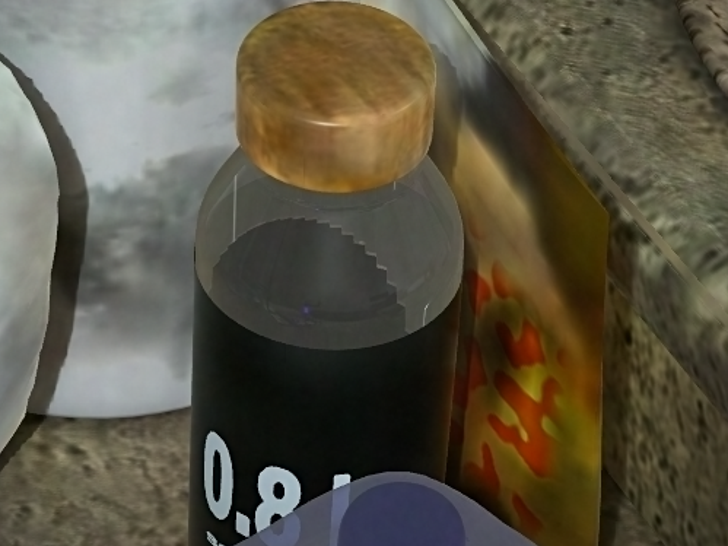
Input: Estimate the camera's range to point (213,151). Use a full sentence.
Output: Point (213,151) lies at roughly 984 millimetres from the camera.
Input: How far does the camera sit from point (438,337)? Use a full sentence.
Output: From the viewpoint of this photo, point (438,337) is 864 millimetres away.
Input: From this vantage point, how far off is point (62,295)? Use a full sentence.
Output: The camera's distance to point (62,295) comes out to 1011 millimetres.
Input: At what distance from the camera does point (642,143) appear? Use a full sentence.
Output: From where the picture was taken, point (642,143) is about 976 millimetres away.
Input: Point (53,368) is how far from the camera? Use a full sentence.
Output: The z-distance from the camera to point (53,368) is 1032 millimetres.
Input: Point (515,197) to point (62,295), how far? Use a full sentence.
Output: The actual distance between point (515,197) and point (62,295) is close to 187 millimetres.
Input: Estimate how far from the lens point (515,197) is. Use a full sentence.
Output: In camera coordinates, point (515,197) has a depth of 883 millimetres.
